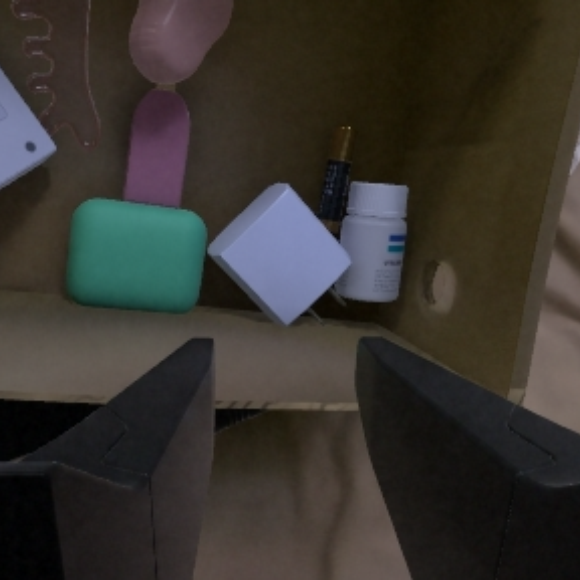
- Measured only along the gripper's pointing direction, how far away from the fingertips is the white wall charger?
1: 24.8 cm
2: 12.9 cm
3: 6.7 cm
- 2: 12.9 cm
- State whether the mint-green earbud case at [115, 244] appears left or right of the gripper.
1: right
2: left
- 2: left
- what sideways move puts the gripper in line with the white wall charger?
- Right by 1.8 cm
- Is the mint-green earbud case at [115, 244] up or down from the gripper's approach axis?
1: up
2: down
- 2: down
